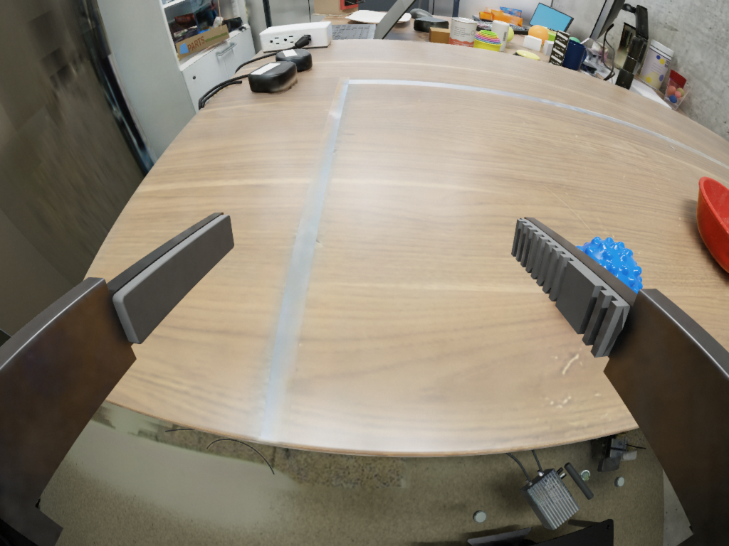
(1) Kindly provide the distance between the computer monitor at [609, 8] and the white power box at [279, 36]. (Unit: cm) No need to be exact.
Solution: About 98cm apart.
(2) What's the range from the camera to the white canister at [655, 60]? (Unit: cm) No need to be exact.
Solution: 71cm or so.
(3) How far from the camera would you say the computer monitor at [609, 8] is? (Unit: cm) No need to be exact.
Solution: Close to 53cm.
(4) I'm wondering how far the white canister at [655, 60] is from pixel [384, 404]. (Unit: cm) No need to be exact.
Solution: It comes to 160cm.
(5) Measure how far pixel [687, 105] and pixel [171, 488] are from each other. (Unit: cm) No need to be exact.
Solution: Looks like 239cm.
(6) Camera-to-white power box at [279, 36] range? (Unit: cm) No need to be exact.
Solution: It's roughly 51cm from the lens.
